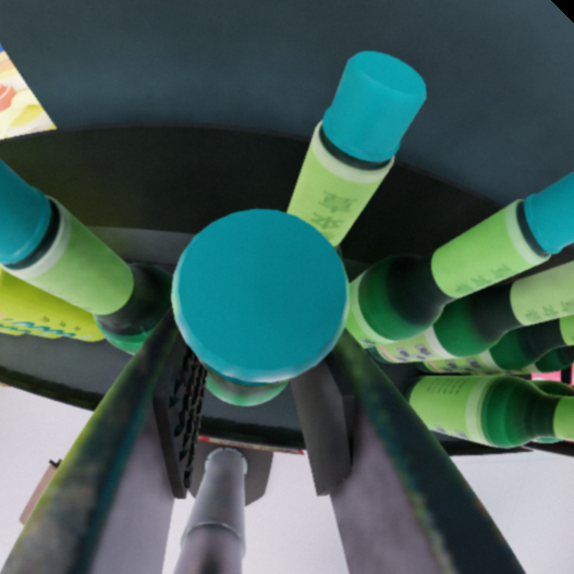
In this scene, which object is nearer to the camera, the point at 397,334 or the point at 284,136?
the point at 284,136

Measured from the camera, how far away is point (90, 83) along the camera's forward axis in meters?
0.10

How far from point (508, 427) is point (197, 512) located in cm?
83.1

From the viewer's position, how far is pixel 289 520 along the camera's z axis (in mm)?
1289

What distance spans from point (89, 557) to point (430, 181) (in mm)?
156

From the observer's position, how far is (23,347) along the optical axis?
0.23 metres

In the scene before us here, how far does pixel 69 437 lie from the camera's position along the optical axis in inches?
48.11

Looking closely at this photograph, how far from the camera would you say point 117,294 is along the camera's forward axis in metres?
0.09

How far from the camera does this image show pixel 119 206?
7.00 inches

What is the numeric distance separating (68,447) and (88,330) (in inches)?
64.58

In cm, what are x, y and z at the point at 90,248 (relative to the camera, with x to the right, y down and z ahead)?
(-5.1, -1.2, 7.0)

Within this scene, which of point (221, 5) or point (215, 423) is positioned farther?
point (215, 423)

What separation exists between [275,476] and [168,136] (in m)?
1.60

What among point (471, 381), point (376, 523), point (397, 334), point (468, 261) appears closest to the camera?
point (376, 523)

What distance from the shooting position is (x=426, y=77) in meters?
0.09

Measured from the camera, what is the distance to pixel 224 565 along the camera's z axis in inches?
16.82

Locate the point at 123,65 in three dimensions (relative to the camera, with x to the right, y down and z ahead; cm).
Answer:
(-6.2, -9.6, 9.3)
